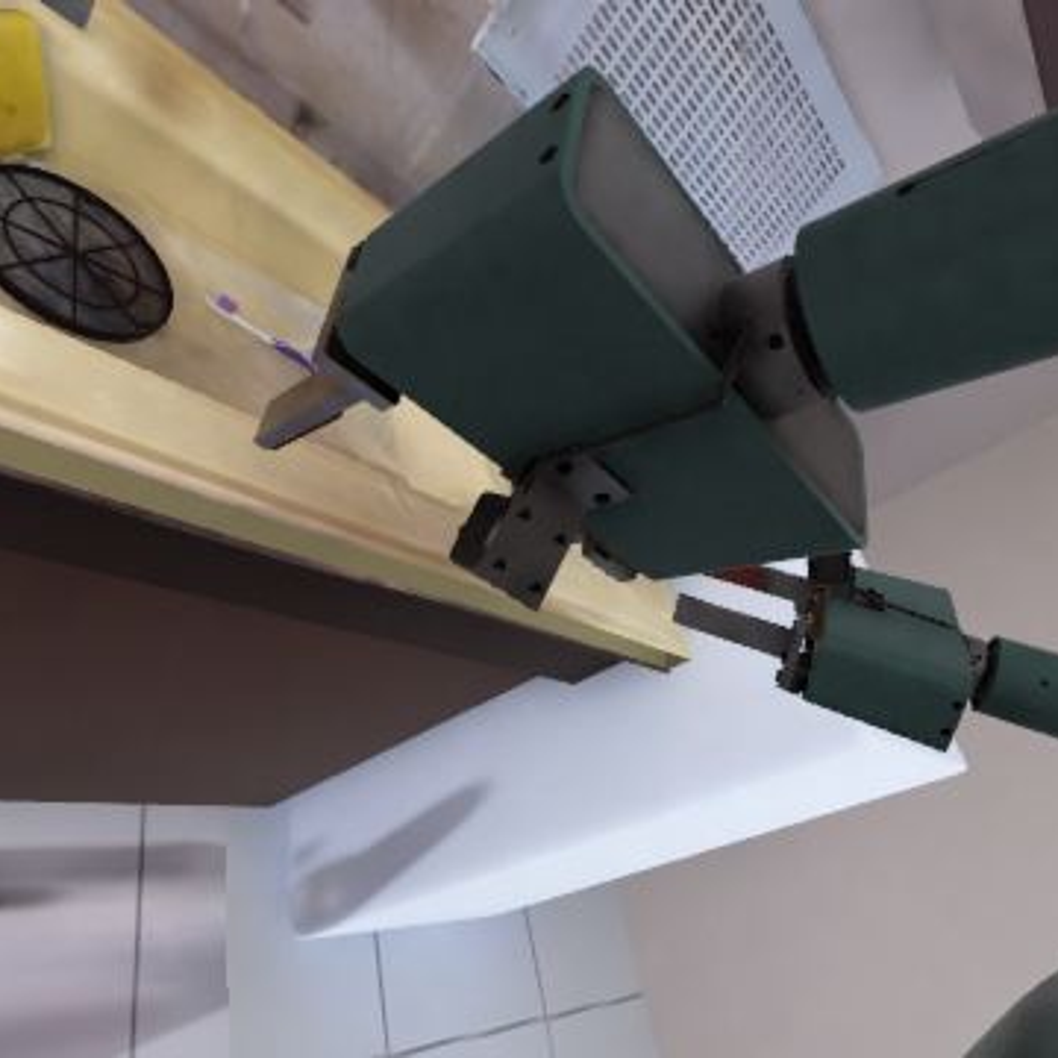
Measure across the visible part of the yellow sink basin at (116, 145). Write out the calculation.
Physical span ≈ 8.5 cm
Edges: (174, 223), (224, 152)
Span in pixels = √((224 − 174)² + (223 − 152)²) = 87 px
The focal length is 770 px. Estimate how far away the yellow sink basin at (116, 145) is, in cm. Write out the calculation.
Distance = focal length × physical span ÷ span in pixels = 770 × 8.5 ÷ 87 = 75.2 cm
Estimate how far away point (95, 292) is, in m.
0.653
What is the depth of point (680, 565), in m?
0.262
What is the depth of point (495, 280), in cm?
16.1
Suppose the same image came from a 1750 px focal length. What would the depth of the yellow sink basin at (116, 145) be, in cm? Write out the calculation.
Distance = focal length × physical span ÷ span in pixels = 1750 × 8.5 ÷ 87 = 171.0 cm
